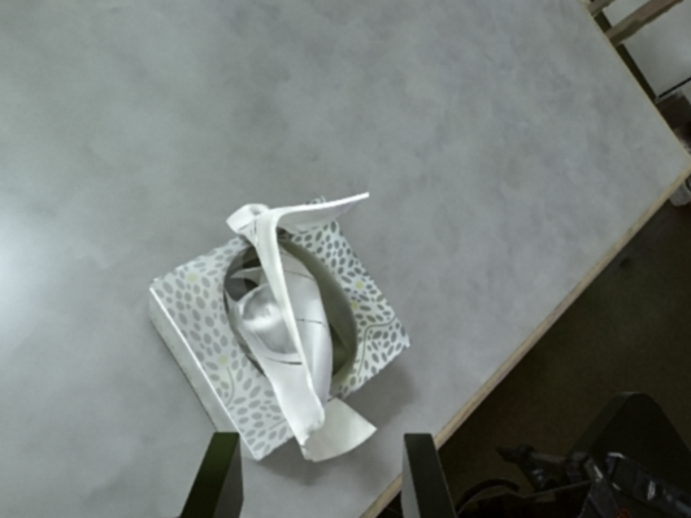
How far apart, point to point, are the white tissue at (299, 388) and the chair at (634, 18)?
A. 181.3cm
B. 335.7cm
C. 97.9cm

C

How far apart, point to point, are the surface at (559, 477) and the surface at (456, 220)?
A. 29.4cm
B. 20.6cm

A

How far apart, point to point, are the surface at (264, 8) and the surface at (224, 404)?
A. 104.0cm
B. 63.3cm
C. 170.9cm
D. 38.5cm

D

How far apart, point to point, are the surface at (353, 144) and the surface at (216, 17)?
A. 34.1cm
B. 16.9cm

B

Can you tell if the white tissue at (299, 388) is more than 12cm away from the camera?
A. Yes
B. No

A

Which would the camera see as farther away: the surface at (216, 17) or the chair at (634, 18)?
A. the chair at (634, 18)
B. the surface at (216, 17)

A

